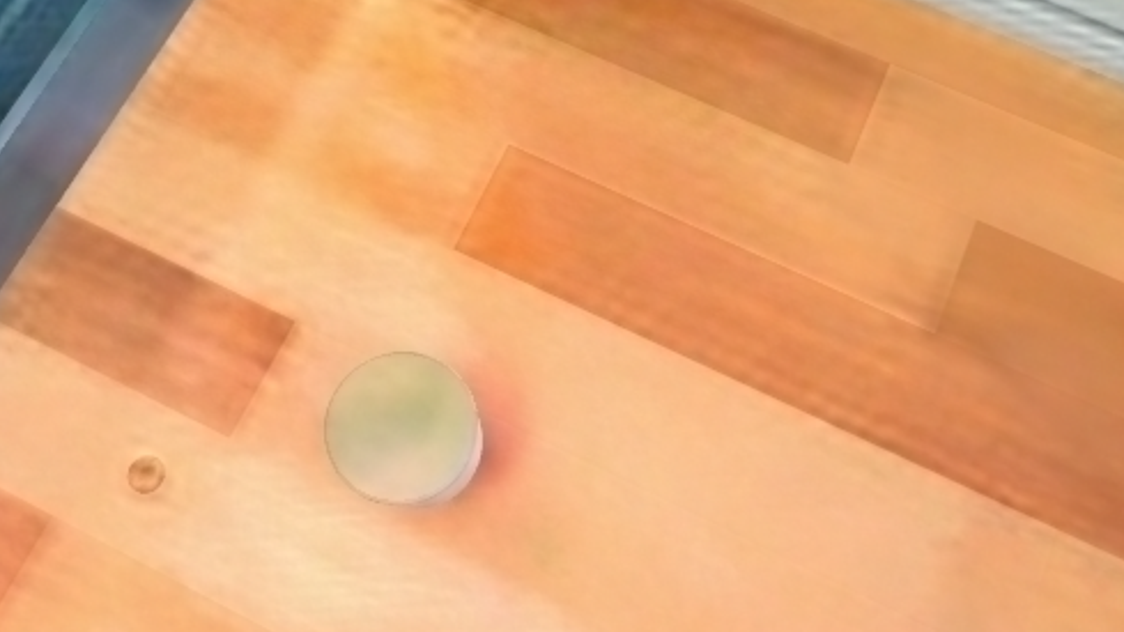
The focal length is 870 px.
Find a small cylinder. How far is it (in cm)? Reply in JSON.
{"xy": [410, 421], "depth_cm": 15.9}
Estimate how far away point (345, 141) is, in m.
0.206
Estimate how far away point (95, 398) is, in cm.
19.0
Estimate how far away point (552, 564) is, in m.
0.182
